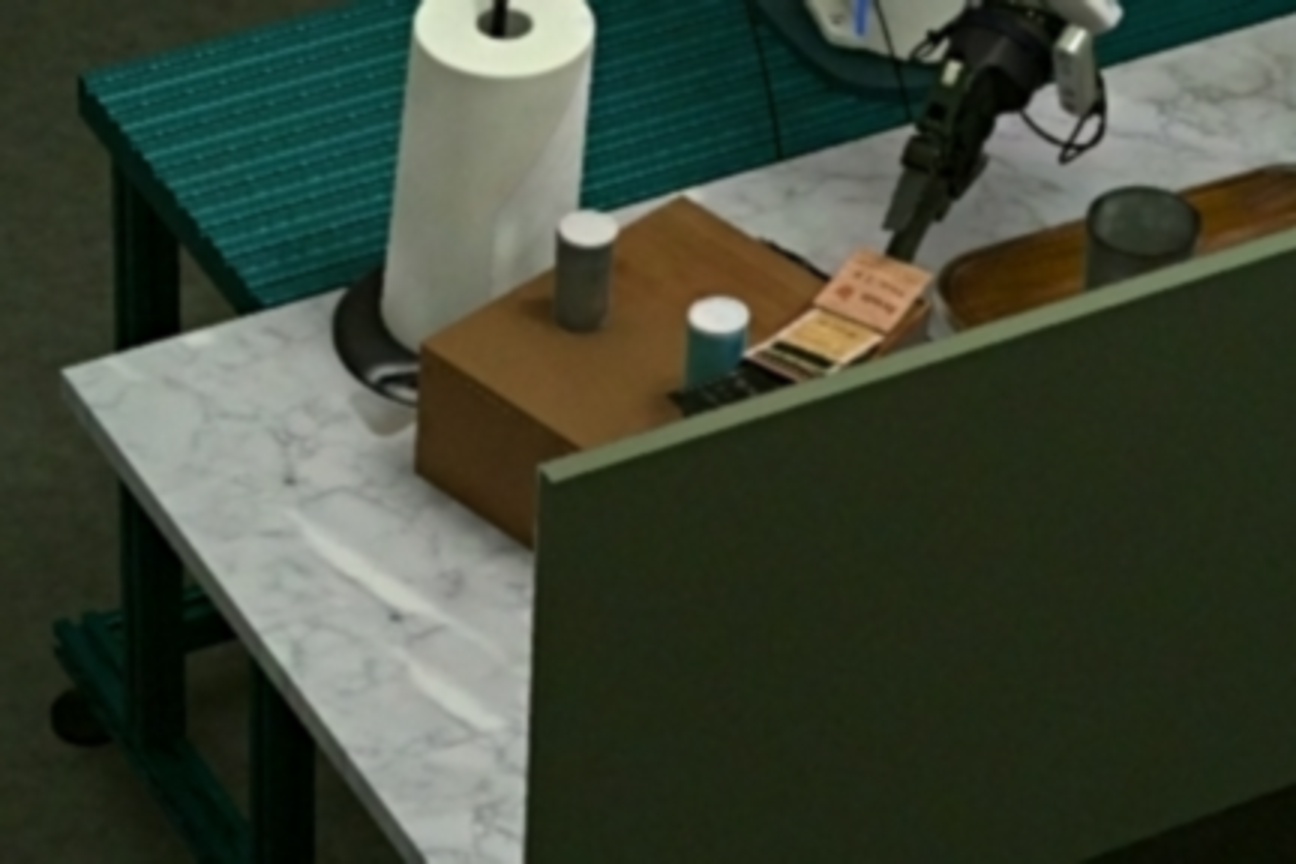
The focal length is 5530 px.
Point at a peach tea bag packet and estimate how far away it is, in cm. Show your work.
Pixel: (871, 274)
Edge pixels: (837, 274), (911, 304)
Size in the image = √((911 - 837)² + (304 - 274)²) = 80 px
Actual size ≈ 6.3 cm
Distance from the camera = focal length × actual size / size in the image = 5530 × 6.3 / 80 = 435.5 cm
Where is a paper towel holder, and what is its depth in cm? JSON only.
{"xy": [385, 379], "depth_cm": 432.7}
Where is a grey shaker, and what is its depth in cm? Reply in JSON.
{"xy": [580, 283], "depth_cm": 416.7}
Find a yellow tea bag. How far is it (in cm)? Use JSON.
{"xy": [823, 334], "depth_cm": 410.4}
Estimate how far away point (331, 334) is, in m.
4.39
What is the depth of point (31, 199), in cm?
596.2
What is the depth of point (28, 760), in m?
5.26
